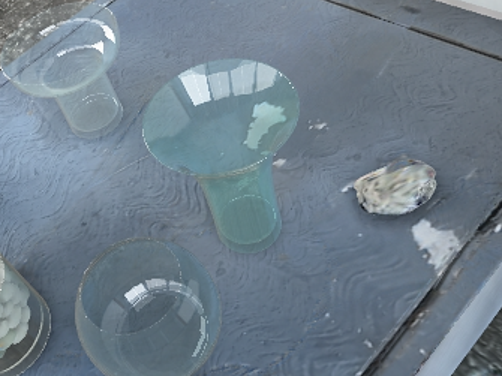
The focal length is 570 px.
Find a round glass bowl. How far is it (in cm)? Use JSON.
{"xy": [141, 318], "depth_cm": 71.6}
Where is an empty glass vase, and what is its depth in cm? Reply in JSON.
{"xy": [50, 54], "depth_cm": 91.7}
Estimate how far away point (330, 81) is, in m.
0.896
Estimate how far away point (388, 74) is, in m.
0.874
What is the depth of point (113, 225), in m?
0.828
